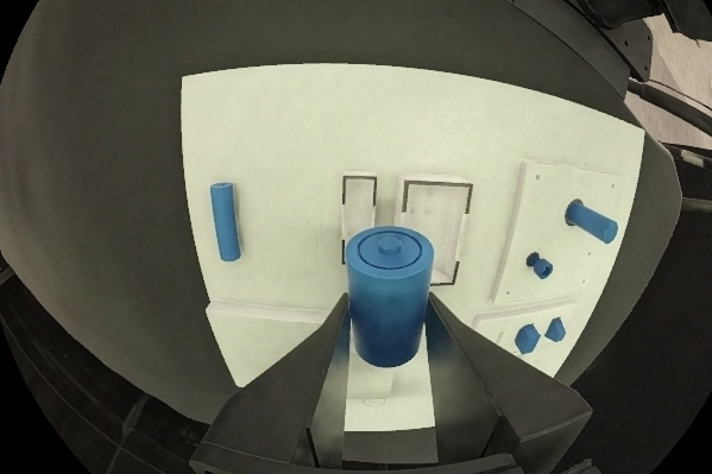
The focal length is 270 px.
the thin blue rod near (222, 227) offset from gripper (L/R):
left by 10 centimeters
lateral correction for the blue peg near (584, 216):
right
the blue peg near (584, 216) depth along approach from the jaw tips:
4 centimeters
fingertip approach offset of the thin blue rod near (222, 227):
4 centimeters
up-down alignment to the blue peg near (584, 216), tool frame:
up by 3 centimeters
